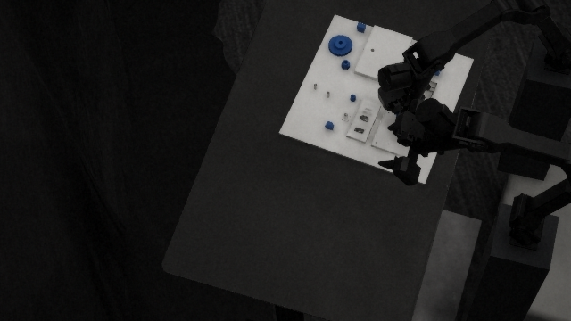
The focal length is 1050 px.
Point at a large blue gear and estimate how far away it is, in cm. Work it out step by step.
Position in the image: (343, 45)
Edges: (328, 45), (352, 45)
Size in the image = 352 − 328 = 24 px
Actual size ≈ 6.2 cm
Depth = focal length × actual size / size in the image = 1050 × 6.2 / 24 = 271.2 cm
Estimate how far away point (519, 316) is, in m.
2.75
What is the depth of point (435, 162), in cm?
257.7
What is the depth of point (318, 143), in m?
2.60
